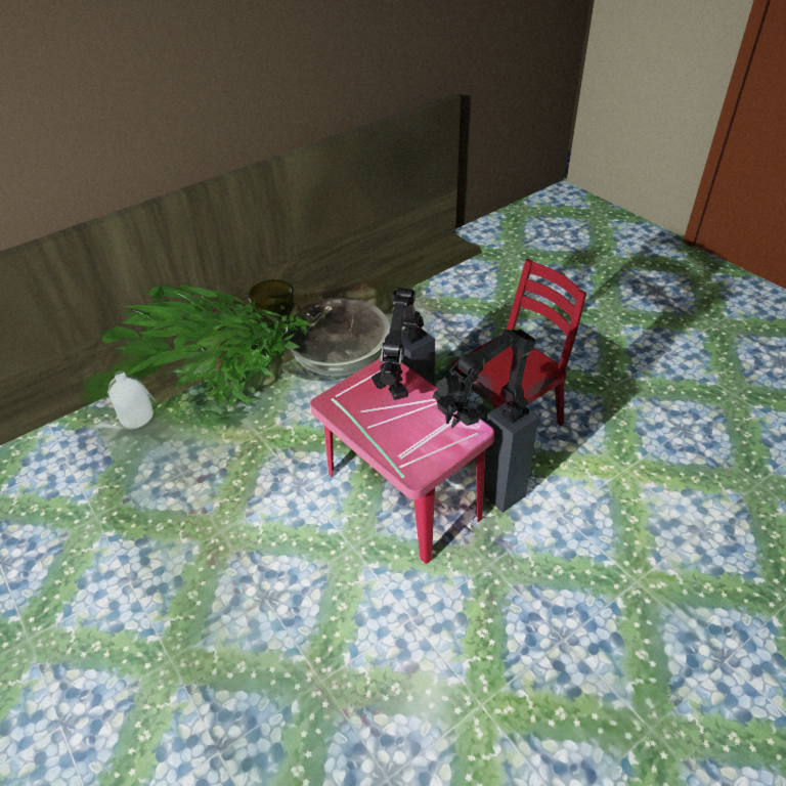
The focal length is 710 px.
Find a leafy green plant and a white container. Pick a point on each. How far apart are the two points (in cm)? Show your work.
Leafy green plant: at (230, 341), depth ≈ 321.4 cm
White container: at (123, 393), depth ≈ 332.8 cm
Difference in the image plane ≈ 58.0 cm
Depth difference = 332.8 - 321.4 = 11.4 cm
Total distance = √(difference in the image plane² + depth difference²) = √(58.0² + 11.4²) = 59.1 cm
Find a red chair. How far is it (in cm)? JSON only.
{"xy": [533, 386], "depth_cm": 309.1}
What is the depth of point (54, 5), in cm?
262.7
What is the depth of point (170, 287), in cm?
347.4
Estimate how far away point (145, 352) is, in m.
3.311
